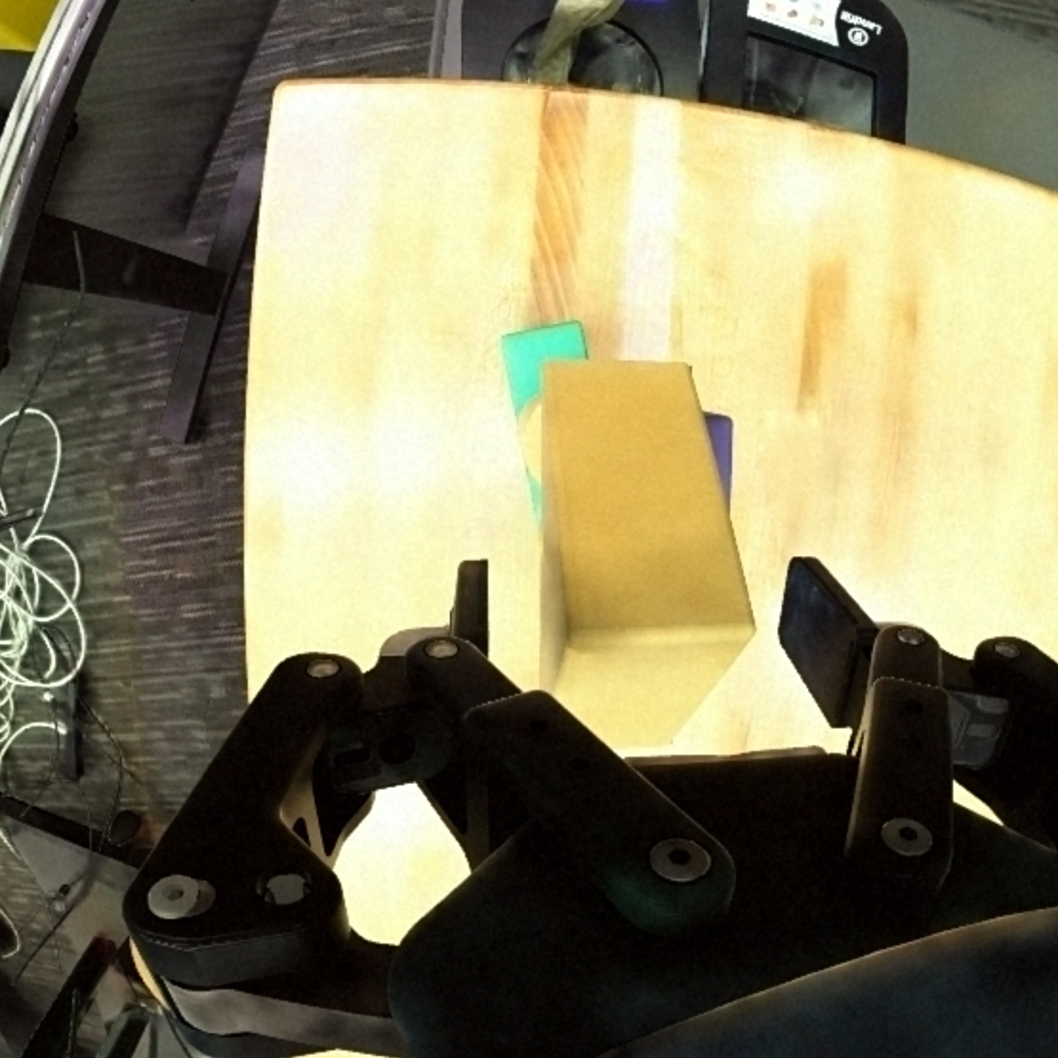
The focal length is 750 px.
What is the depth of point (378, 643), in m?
0.427
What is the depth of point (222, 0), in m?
1.188
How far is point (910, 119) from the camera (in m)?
1.241
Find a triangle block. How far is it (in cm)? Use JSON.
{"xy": [614, 647], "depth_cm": 13.8}
